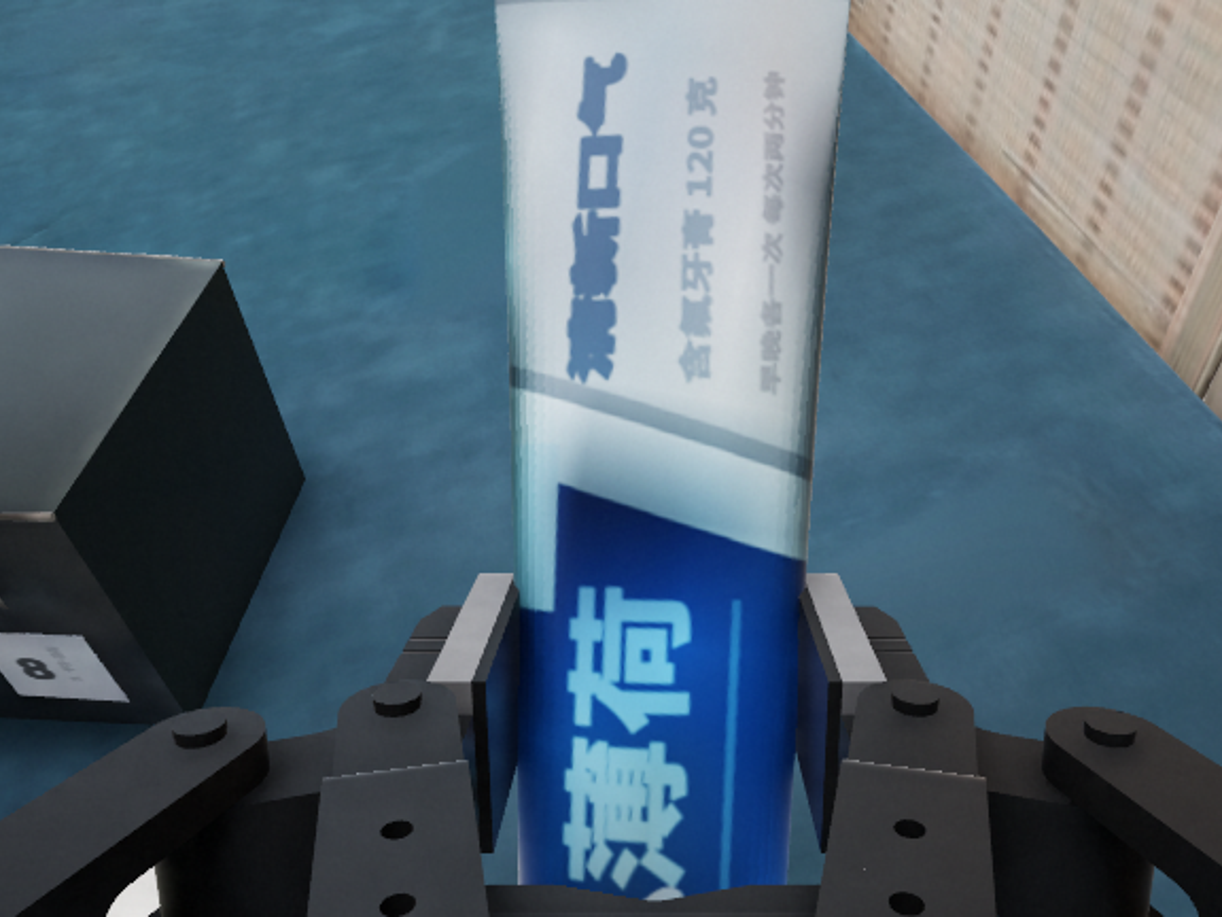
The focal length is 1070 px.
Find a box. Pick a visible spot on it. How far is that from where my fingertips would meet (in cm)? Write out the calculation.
Where the fingertips would meet: pixel (659, 651), depth ≈ 15.2 cm
Box: pixel (96, 538), depth ≈ 27.4 cm
Forward = object depth − fingertip depth = 27.4 − 15.2 = 12.2 cm
Right of the fingertips ≈ -14.6 cm
Down from the fingertips ≈ -0.7 cm
Straight-line distance = √(forward² + right² + down²) = √(12.2² + (-14.6)² + (-0.7)²) = 19.0 cm
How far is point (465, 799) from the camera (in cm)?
8.6
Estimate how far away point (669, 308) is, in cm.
14.2
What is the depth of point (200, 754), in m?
0.102
